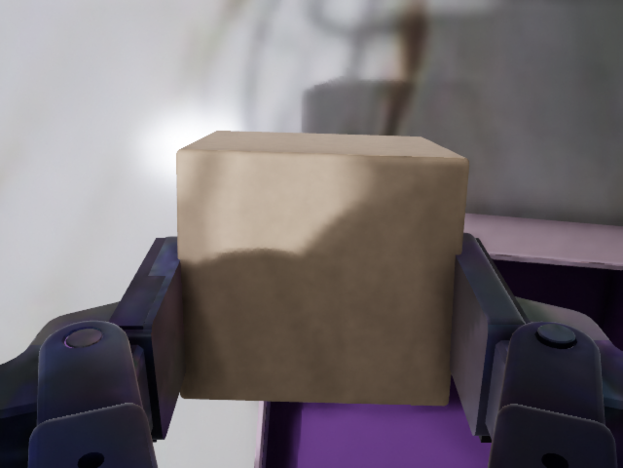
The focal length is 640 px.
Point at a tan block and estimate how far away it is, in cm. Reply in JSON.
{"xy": [363, 288], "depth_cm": 11.9}
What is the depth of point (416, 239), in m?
0.117
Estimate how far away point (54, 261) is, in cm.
26.6
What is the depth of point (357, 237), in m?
0.116
